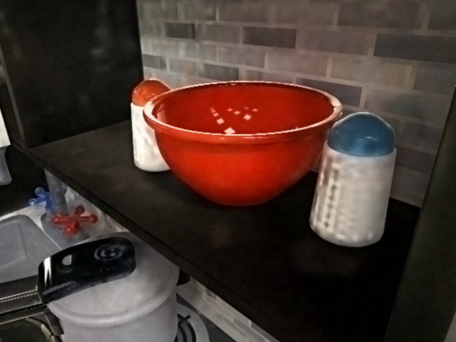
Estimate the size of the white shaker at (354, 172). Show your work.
Real span: about 6.2 cm
Opposite edges: (342, 246), (365, 112)
Span in pixels = sqrt((365 - 342)^2 + (246 - 112)^2) = 136 px
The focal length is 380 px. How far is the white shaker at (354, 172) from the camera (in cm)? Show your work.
Distance from the camera = focal length * real span / span in pixels = 380 * 6.2 / 136 = 17.3 cm
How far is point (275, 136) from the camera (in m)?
0.17
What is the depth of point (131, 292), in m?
0.33
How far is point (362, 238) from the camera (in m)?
0.18
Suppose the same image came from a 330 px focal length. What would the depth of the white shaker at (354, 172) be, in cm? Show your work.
Distance from the camera = focal length * real span / span in pixels = 330 * 6.2 / 136 = 15.0 cm
